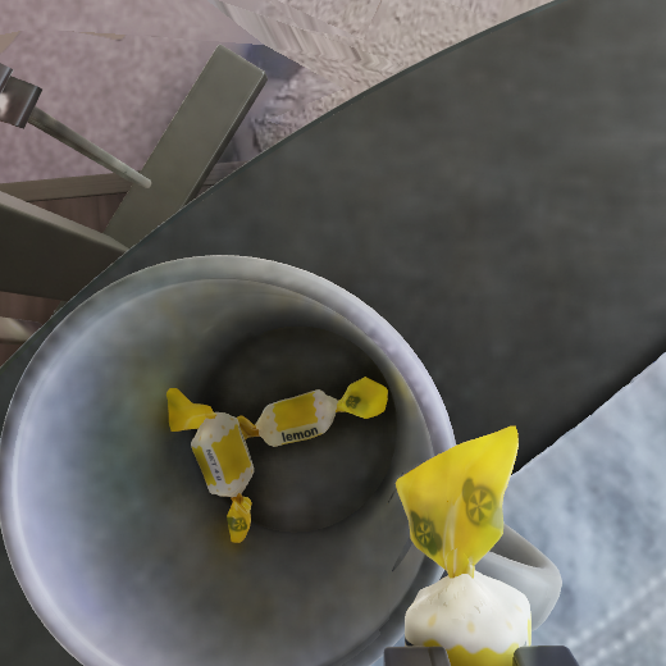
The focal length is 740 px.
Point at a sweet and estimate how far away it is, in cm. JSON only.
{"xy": [220, 433], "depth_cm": 21.6}
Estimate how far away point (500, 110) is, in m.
0.243
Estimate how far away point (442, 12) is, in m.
0.974
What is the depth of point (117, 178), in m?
0.998
